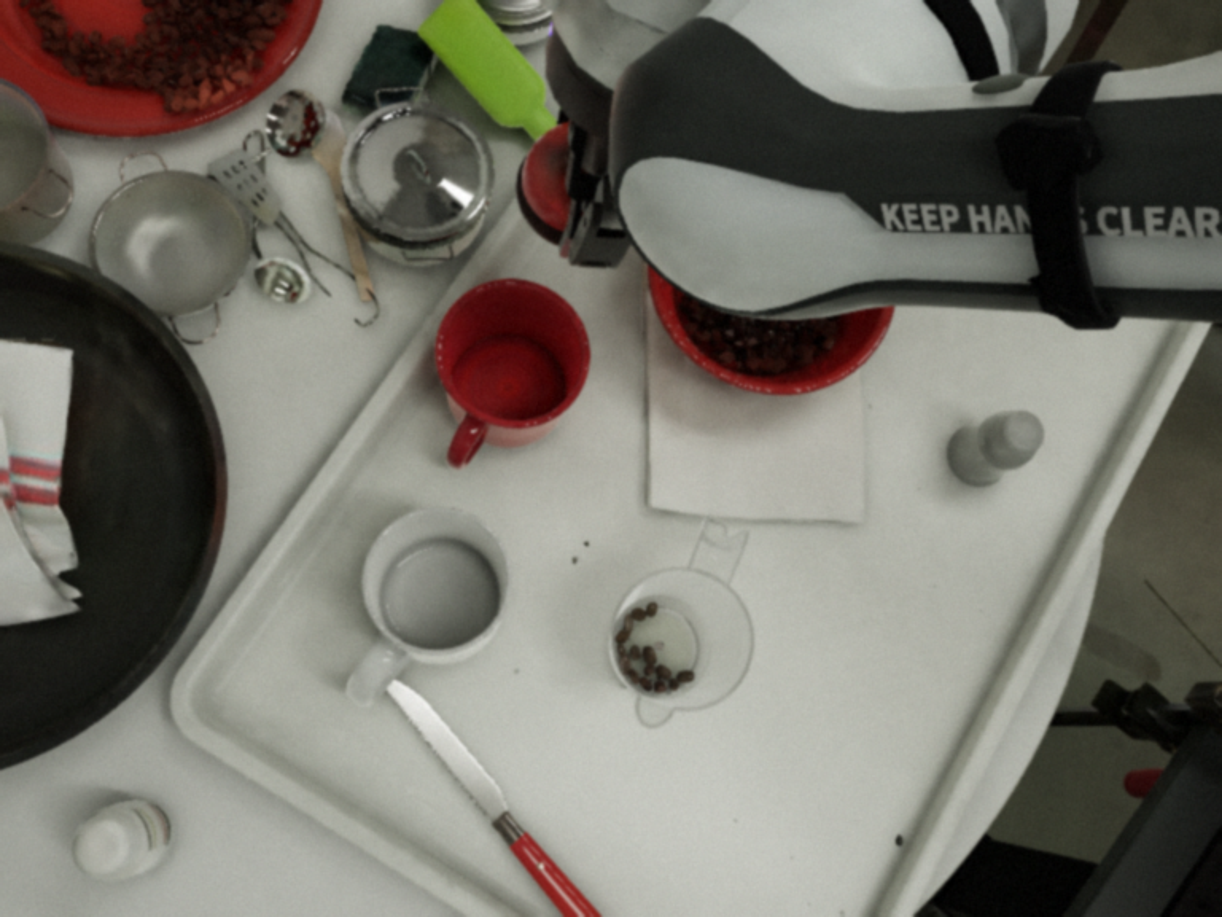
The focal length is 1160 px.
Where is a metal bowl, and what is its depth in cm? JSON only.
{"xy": [183, 271], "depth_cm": 74.9}
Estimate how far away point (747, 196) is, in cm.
33.0
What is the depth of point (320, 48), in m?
0.806
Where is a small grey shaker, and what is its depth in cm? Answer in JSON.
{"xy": [995, 444], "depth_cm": 73.5}
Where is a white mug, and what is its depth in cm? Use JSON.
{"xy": [449, 600], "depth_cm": 72.1}
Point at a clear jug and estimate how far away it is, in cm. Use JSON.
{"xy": [699, 593], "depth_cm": 70.4}
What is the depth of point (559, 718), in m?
0.719
